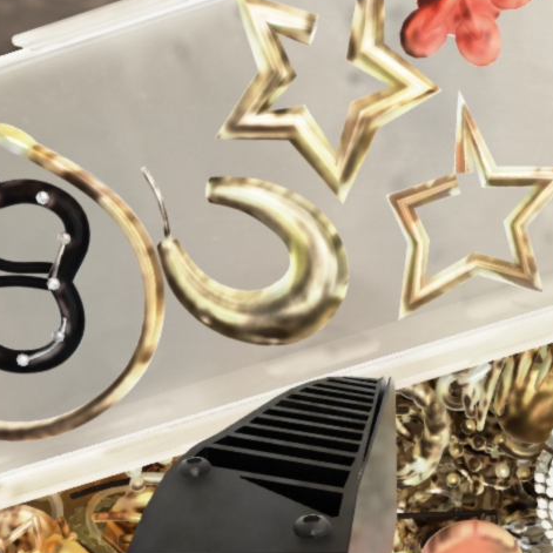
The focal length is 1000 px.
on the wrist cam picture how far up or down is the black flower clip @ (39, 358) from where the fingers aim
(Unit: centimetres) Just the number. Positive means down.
-0.7

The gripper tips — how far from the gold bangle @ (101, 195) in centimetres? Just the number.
7.9

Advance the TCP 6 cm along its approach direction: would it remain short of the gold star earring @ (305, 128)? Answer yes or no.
no

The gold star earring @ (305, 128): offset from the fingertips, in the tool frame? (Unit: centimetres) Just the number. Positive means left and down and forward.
3.0, -4.7, 2.7

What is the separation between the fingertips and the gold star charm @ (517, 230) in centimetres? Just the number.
4.0

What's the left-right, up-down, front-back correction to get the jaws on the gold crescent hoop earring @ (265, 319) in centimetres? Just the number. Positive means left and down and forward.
3.7, -1.4, 2.2

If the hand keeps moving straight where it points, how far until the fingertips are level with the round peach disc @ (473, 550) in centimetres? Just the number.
4.1

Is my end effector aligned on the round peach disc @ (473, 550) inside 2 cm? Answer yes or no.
no

